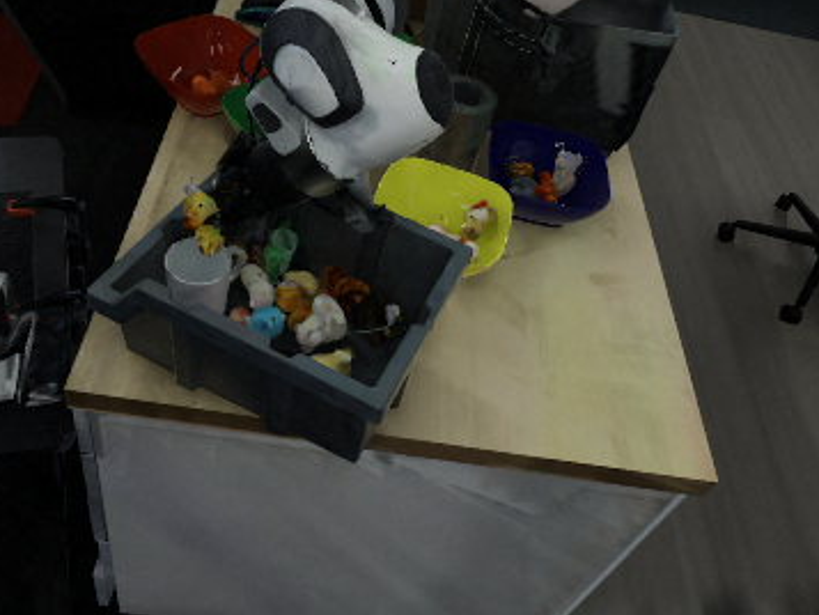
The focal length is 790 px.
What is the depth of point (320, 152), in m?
0.746
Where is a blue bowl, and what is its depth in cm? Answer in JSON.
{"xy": [519, 141], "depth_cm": 133.5}
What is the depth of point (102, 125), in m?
2.570
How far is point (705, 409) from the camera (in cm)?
223.6
